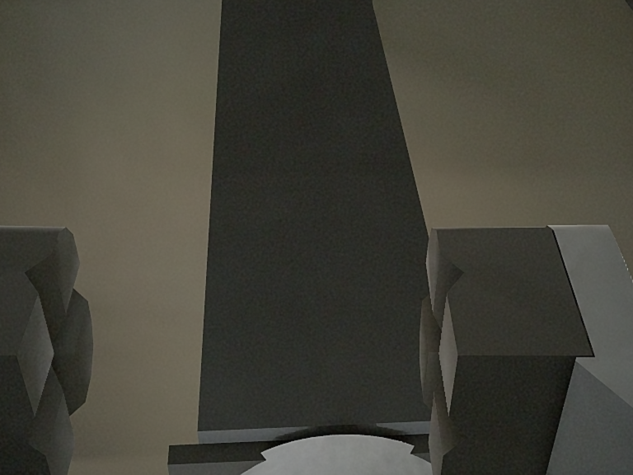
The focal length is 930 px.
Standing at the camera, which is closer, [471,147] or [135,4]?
[135,4]

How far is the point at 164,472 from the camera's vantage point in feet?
6.077

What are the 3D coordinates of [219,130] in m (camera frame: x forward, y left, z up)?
(0.695, 0.072, 0.079)

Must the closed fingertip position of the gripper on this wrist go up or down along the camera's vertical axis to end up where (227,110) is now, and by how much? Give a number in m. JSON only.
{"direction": "up", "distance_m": 0.100}

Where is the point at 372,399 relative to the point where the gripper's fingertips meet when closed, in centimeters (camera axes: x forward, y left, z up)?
(40.2, -3.5, -8.1)

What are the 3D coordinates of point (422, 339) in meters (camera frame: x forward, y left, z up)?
(0.085, -0.010, -0.009)

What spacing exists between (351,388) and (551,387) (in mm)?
432

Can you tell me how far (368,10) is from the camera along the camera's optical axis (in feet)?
2.809

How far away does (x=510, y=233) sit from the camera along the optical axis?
76 mm

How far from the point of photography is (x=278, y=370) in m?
0.504

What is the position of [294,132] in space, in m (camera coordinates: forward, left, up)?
(0.692, 0.016, 0.078)

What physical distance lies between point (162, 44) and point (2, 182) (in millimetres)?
344

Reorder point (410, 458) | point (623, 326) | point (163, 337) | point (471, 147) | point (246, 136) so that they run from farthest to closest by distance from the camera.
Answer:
point (163, 337), point (471, 147), point (246, 136), point (410, 458), point (623, 326)

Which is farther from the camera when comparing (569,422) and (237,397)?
(237,397)

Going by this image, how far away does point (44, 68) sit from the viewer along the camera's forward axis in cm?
129.2

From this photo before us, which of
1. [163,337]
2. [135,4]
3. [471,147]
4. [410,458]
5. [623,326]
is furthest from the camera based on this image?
[163,337]

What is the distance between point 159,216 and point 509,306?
4.648 ft

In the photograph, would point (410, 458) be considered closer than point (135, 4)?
Yes

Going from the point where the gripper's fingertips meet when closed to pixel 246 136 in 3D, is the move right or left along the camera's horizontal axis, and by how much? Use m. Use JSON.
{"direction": "left", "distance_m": 0.046}

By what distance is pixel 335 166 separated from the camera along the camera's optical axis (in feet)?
2.153

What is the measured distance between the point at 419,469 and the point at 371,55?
41.6cm

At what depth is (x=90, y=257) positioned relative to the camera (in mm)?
1504

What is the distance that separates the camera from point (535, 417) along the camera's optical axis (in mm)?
69

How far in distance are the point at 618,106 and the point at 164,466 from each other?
3.568 feet

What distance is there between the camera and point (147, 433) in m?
1.777

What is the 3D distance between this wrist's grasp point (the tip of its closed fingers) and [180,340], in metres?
1.573

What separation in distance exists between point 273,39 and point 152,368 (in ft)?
3.227
